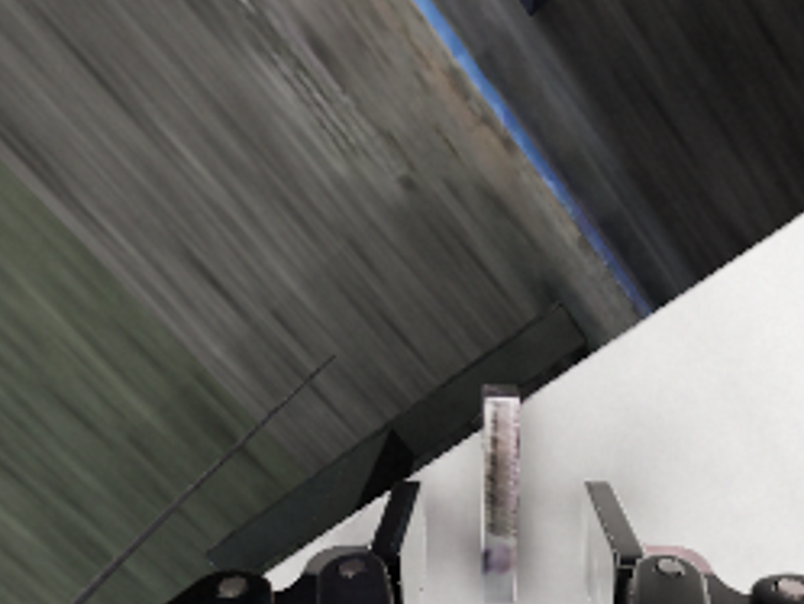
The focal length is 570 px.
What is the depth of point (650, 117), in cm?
77.8
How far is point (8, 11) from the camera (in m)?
0.740
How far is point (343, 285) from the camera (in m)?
0.841
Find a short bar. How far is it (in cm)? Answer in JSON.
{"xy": [498, 418], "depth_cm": 13.5}
